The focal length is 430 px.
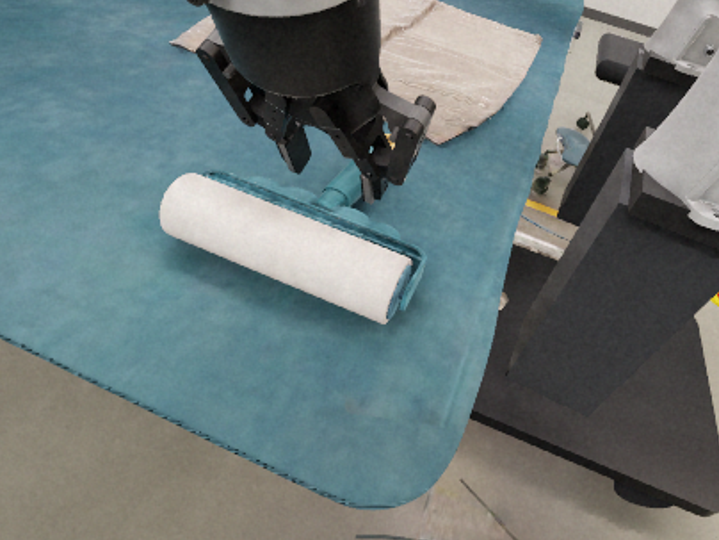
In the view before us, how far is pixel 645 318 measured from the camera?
482 millimetres

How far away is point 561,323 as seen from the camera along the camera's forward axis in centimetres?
55.1

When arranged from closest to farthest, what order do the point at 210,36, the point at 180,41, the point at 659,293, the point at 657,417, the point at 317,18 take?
1. the point at 317,18
2. the point at 210,36
3. the point at 659,293
4. the point at 180,41
5. the point at 657,417

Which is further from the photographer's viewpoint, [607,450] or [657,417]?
[657,417]

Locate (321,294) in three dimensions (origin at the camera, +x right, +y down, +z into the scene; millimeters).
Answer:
(-21, 16, 273)

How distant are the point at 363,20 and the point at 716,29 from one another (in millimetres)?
813

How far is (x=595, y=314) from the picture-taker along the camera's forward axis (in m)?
0.515

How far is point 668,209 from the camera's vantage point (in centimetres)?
38.1

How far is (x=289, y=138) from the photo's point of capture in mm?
305

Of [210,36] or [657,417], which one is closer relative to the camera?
[210,36]

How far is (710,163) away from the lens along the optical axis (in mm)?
354

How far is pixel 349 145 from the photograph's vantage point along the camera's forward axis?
25.2 cm

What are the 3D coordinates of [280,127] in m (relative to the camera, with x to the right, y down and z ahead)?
(-0.045, -0.087, 0.272)

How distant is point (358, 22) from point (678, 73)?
802mm

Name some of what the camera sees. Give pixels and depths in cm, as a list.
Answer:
- lint roller (257, 223): 27.5 cm

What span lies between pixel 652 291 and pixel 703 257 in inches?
2.66

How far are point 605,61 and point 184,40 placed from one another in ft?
4.784

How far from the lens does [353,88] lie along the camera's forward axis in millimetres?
217
